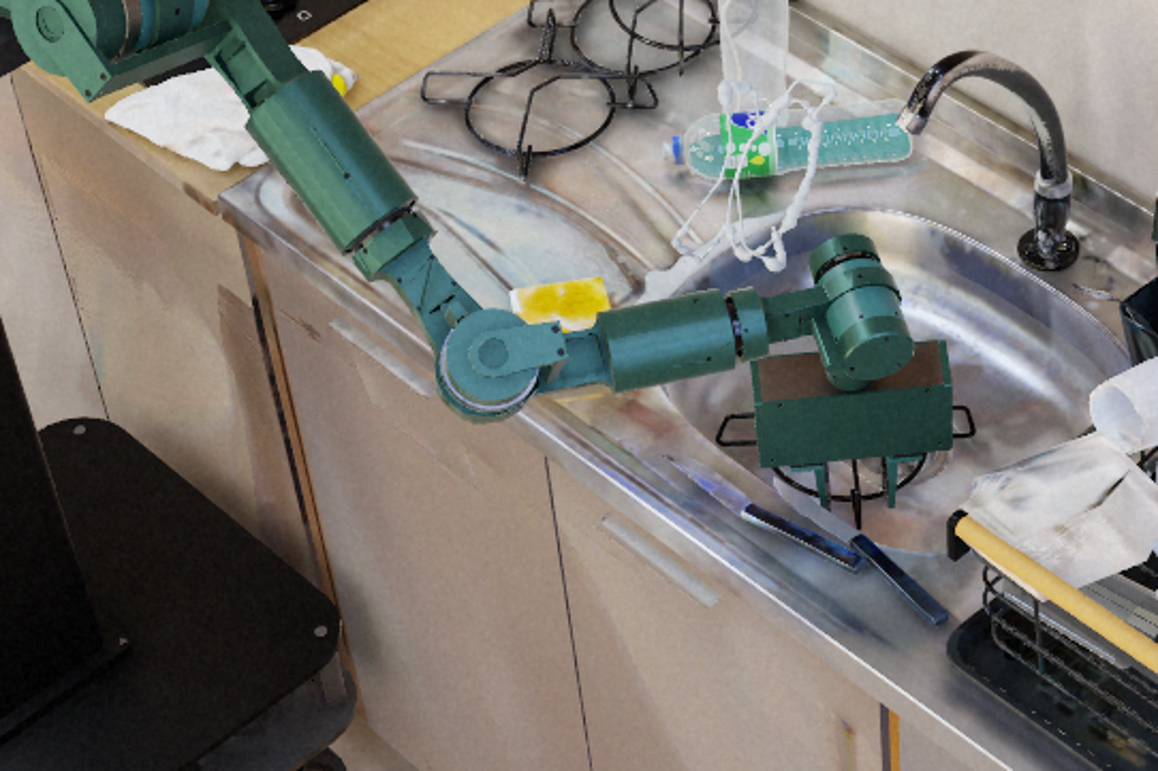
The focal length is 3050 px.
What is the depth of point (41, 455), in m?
2.739
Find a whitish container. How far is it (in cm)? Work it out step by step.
Pixel: (1118, 513)
Endpoints: (1014, 461), (1151, 552)
Size in pixels = √((1151 − 1014)² + (552 − 461)²) = 164 px
Physical size ≈ 12.0 cm
Depth = focal length × physical size ÷ size in pixels = 3050 × 12.0 ÷ 164 = 223.2 cm
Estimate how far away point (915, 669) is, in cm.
224.7
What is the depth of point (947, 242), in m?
2.611
